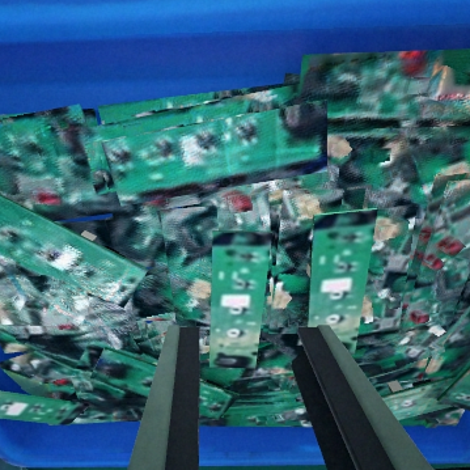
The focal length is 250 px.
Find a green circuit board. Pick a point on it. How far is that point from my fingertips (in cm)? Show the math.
Where the fingertips would meet: pixel (246, 346), depth ≈ 10.1 cm
Green circuit board: pixel (240, 255), depth ≈ 11.4 cm
Ahead = object depth − fingertip depth = 11.4 − 10.1 = 1.3 cm
Right of the fingertips ≈ -0.1 cm
Down from the fingertips ≈ -3.4 cm
Total distance = √(ahead² + right² + down²) = √(1.3² + (-0.1)² + (-3.4)²) = 3.6 cm
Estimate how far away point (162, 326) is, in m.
0.161
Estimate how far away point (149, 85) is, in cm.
11.1
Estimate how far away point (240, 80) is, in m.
0.110
